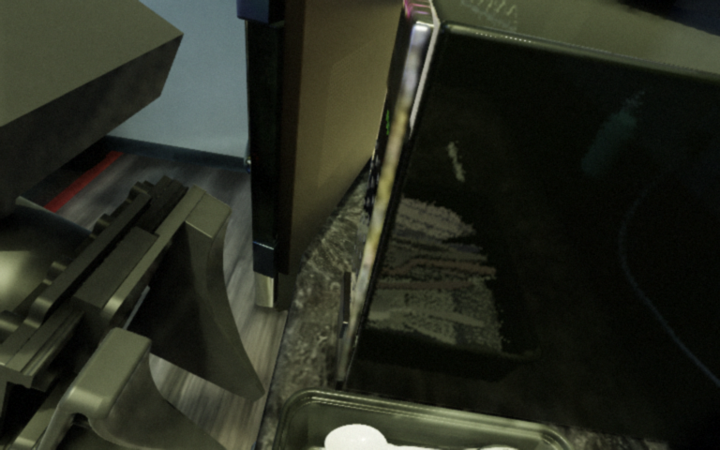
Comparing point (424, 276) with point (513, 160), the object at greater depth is point (424, 276).
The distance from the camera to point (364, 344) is 31.8 cm.
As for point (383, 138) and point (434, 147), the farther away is point (383, 138).
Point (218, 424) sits 105.6 cm from the camera.
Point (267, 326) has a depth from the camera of 132.1 cm.
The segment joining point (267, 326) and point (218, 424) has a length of 34.4 cm.
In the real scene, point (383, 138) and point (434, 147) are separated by 6.6 cm, point to point.
